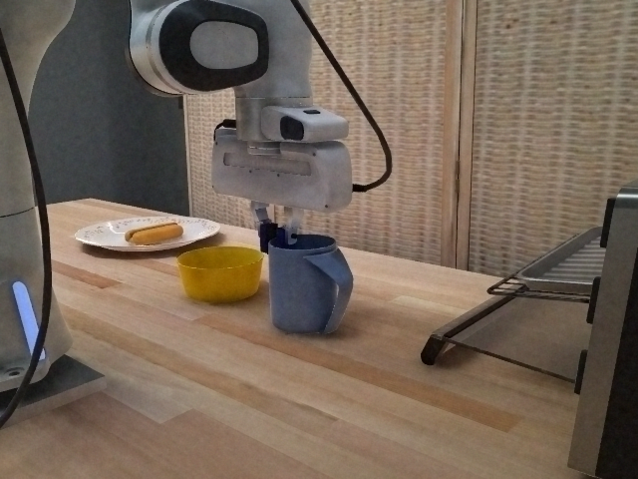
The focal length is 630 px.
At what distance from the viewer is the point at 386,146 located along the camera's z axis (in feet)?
1.913

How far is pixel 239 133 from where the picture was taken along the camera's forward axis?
2.281 feet

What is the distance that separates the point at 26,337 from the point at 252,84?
331mm

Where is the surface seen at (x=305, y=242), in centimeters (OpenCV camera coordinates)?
(-1.6, 0.4, 76.4)

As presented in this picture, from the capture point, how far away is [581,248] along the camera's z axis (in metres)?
0.692

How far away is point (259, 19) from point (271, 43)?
1.08 inches

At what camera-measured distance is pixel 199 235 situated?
1.176 m

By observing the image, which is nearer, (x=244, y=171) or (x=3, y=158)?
(x=3, y=158)

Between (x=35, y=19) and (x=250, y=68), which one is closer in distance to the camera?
(x=35, y=19)

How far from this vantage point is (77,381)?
0.580 m

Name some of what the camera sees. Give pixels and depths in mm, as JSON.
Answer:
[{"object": "white plate", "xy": [116, 241], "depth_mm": 1153}, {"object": "yellow container", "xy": [211, 275], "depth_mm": 808}, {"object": "toy hot dog", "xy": [164, 230], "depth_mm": 1146}, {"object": "blue-grey container", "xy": [309, 300], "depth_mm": 701}]

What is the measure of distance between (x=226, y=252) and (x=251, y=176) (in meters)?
0.215

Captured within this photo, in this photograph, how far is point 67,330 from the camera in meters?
0.622

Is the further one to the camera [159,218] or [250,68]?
[159,218]

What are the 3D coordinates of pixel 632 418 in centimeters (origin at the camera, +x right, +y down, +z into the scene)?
(19.8, 11.3, 39.6)

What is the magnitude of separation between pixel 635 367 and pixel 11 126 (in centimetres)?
51.4

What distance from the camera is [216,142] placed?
30.02 inches

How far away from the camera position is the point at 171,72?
61.4cm
